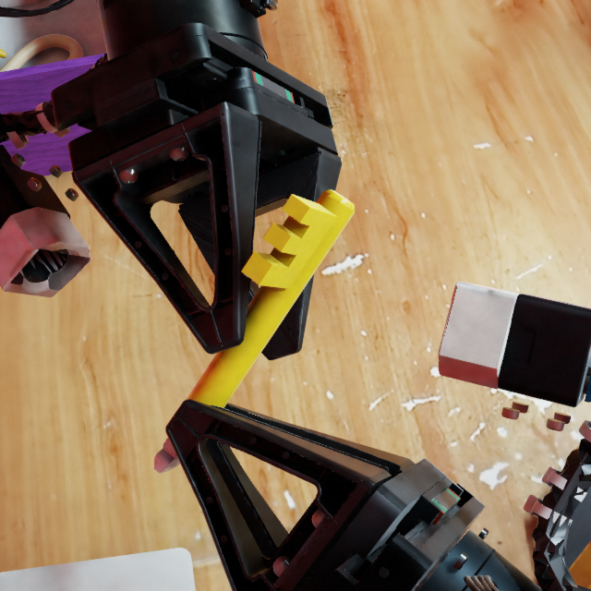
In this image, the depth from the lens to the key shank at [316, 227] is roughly 13.7 inches.
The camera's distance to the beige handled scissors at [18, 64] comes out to 28.4 inches.
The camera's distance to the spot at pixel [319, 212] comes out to 13.5 inches.
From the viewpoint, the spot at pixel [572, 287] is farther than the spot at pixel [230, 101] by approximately 11.5 inches.
